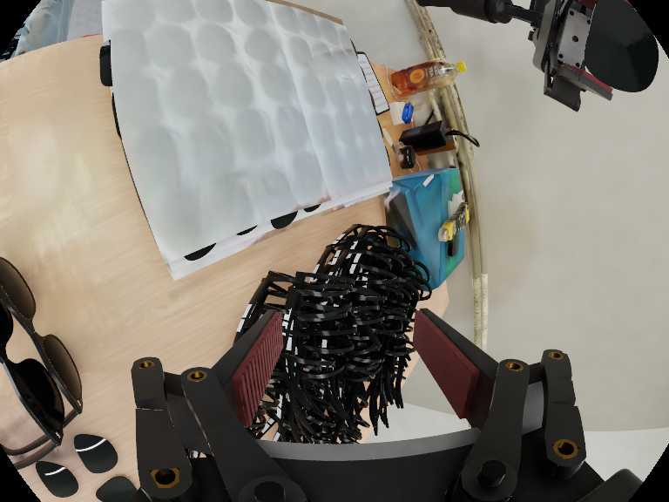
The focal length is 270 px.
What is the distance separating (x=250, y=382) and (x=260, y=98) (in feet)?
0.881

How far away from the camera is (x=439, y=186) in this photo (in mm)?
478

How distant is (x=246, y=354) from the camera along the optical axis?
8.9 cm

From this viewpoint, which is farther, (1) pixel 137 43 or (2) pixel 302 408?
(2) pixel 302 408

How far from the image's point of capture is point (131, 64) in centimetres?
13.8

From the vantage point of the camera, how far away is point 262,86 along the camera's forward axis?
24.5 centimetres

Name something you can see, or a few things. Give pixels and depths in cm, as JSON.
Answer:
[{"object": "bubbled sheet", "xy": [235, 129], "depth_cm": 22.5}, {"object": "black sunglasses", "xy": [55, 355], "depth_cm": 11.3}]

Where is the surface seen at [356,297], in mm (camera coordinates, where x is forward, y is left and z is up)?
(331, -28, -59)

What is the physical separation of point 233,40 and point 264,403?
1.275ft

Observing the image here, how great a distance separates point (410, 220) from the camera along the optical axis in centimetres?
50.2

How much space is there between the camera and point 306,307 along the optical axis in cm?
30.7

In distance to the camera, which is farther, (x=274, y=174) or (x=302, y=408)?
(x=302, y=408)

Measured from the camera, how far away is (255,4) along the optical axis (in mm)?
223

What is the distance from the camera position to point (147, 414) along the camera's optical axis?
1.64 inches

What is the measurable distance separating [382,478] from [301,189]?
282 mm

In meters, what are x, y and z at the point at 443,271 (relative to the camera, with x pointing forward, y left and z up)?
(0.539, -0.235, -0.044)

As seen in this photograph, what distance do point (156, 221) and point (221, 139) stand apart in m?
0.097

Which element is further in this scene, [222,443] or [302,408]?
[302,408]
